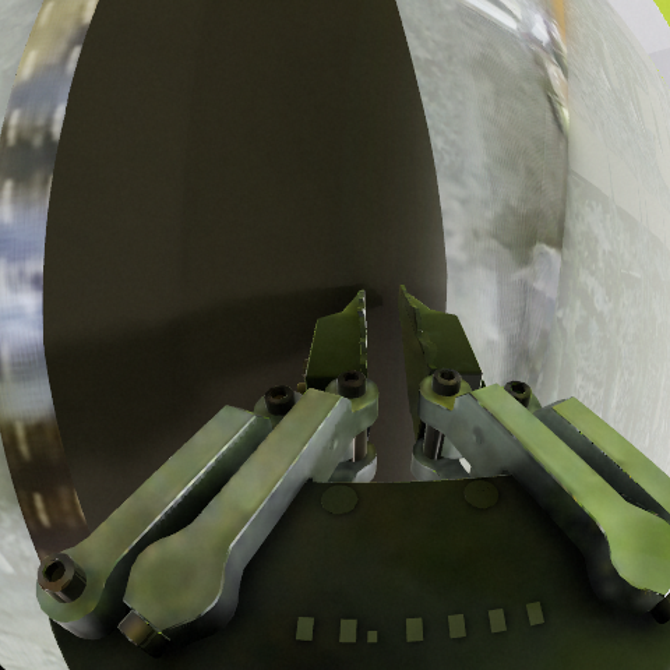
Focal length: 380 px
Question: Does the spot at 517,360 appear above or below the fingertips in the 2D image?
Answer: below

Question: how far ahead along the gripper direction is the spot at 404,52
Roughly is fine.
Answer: around 5 cm

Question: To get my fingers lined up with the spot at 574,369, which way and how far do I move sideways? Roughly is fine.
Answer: right: 17 cm

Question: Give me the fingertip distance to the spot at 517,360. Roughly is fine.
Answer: around 13 cm

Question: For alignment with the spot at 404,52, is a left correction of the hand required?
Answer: no

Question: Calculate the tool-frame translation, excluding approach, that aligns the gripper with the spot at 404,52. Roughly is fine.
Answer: right: 1 cm and up: 9 cm

